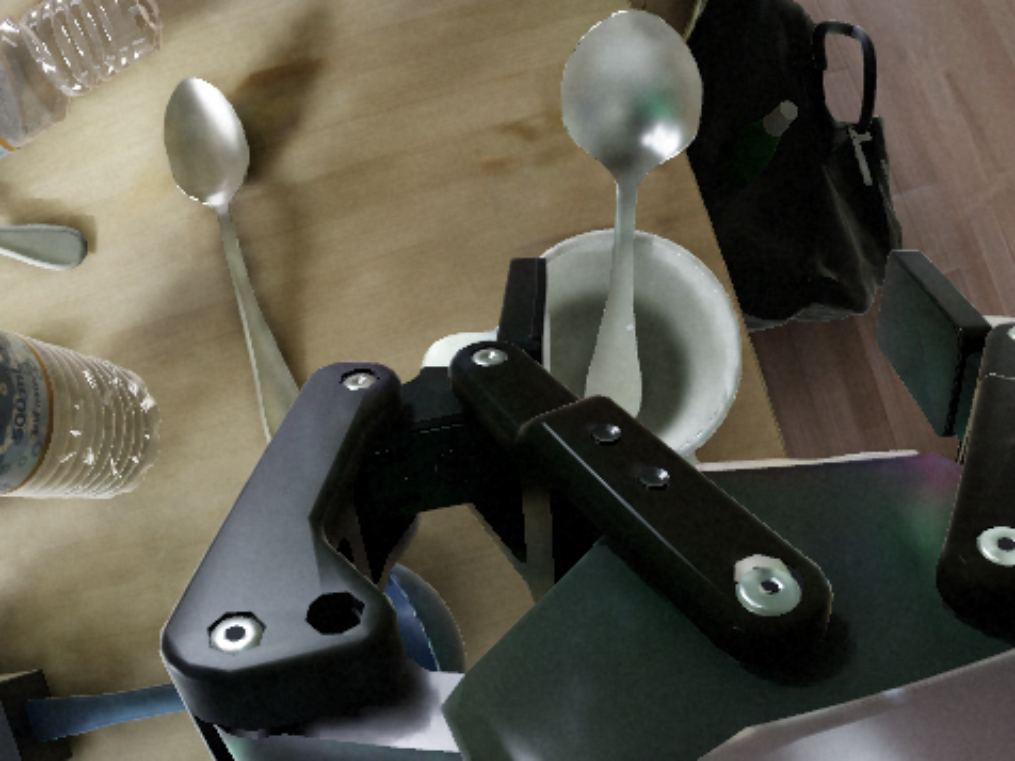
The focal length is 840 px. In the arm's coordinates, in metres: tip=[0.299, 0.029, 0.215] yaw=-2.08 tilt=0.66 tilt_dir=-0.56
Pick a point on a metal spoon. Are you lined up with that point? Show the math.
Metal spoon: at (632, 109)
Going straight down, the gripper lands at: (633, 372)
Offset right in the picture ~ -0.008 m
Offset up in the picture ~ 0.071 m
Picture right, in the arm's axes = (cos(yaw), sin(yaw)) = (cos(-2.08), sin(-2.08)) = (-0.487, -0.873)
Picture up, in the arm's axes = (-sin(yaw), cos(yaw)) = (0.873, -0.487)
Move = offset right * picture right + offset up * picture up = -0.008 * (-0.487, -0.873) + 0.071 * (0.873, -0.487) = (0.066, -0.028) m
Goal = tip + move = (0.299, 0.029) + (0.066, -0.028) = (0.365, 0.001) m
Length of the move = sqrt(0.066**2 + (-0.028)**2) = 0.072 m
Lined up (within 0.02 m)? 0.072 >= 0.02, so no
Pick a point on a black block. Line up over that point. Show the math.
Black block: at (3, 717)
Going straight down, the gripper lands at: (633, 372)
Offset right in the picture ~ -0.285 m
Offset up in the picture ~ -0.161 m
Picture right, in the arm's axes = (cos(yaw), sin(yaw)) = (cos(-2.08), sin(-2.08)) = (-0.487, -0.873)
Picture up, in the arm's axes = (-sin(yaw), cos(yaw)) = (0.873, -0.487)
Move = offset right * picture right + offset up * picture up = -0.285 * (-0.487, -0.873) + (-0.161) * (0.873, -0.487) = (-0.002, 0.327) m
Goal = tip + move = (0.299, 0.029) + (-0.002, 0.327) = (0.297, 0.356) m
Length of the move = sqrt((-0.002)**2 + 0.327**2) = 0.327 m
Lined up before the move (within 0.02 m)? 0.327 >= 0.02, so no
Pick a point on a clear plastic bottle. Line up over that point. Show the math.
Clear plastic bottle: at (33, 73)
Going straight down, the gripper lands at: (633, 372)
Offset right in the picture ~ -0.290 m
Offset up in the picture ~ 0.145 m
Picture right, in the arm's axes = (cos(yaw), sin(yaw)) = (cos(-2.08), sin(-2.08)) = (-0.487, -0.873)
Picture up, in the arm's axes = (-sin(yaw), cos(yaw)) = (0.873, -0.487)
Move = offset right * picture right + offset up * picture up = -0.290 * (-0.487, -0.873) + 0.145 * (0.873, -0.487) = (0.268, 0.183) m
Goal = tip + move = (0.299, 0.029) + (0.268, 0.183) = (0.567, 0.212) m
Length of the move = sqrt(0.268**2 + 0.183**2) = 0.325 m
Lined up before the move (within 0.02 m)? 0.325 >= 0.02, so no
